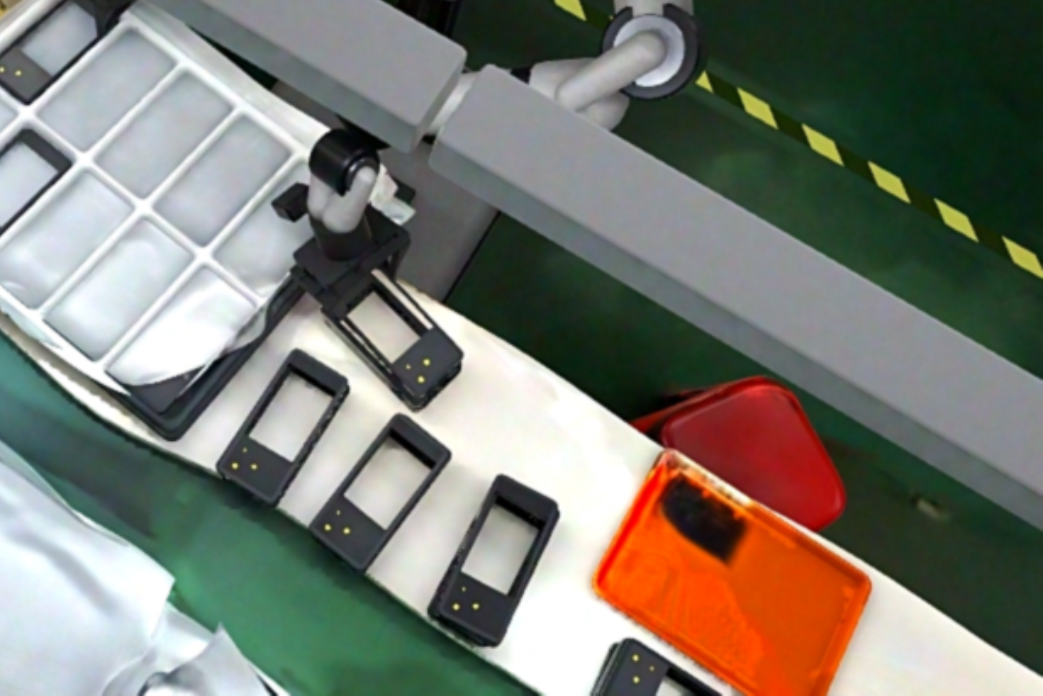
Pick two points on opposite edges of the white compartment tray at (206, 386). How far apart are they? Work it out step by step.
Real size ≈ 36.8 cm
Edge pixels: (11, 304), (208, 73)
Size in pixels = √((208 - 11)² + (304 - 73)²) = 304 px
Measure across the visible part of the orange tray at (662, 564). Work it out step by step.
Real size ≈ 28.1 cm
Edge pixels: (624, 516), (842, 658)
Size in pixels = √((842 - 624)² + (658 - 516)²) = 260 px
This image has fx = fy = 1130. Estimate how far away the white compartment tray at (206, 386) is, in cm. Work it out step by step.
Depth = focal length × real size / size in pixels = 1130 × 36.8 / 304 = 136.8 cm
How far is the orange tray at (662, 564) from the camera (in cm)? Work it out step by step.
Depth = focal length × real size / size in pixels = 1130 × 28.1 / 260 = 122.1 cm
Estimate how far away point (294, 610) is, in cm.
125.6
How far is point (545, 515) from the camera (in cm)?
122.4
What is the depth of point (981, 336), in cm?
222.5
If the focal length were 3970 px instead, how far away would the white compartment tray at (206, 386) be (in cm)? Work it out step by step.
Depth = focal length × real size / size in pixels = 3970 × 36.8 / 304 = 480.6 cm
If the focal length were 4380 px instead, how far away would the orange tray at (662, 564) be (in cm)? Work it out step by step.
Depth = focal length × real size / size in pixels = 4380 × 28.1 / 260 = 473.4 cm
